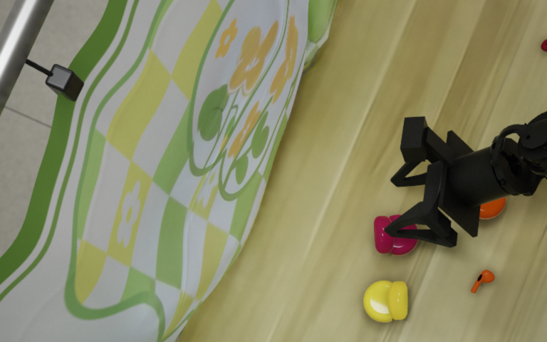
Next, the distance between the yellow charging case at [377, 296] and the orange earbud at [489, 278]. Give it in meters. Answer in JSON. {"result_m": 0.14}
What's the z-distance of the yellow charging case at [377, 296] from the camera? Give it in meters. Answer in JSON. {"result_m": 1.59}
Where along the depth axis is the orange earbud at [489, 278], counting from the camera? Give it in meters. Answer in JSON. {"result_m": 1.59}
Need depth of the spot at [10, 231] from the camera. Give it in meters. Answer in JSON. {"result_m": 2.45}
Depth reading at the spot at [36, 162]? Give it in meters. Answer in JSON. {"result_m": 2.47}
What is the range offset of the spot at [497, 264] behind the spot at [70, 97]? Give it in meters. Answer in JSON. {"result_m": 0.80}
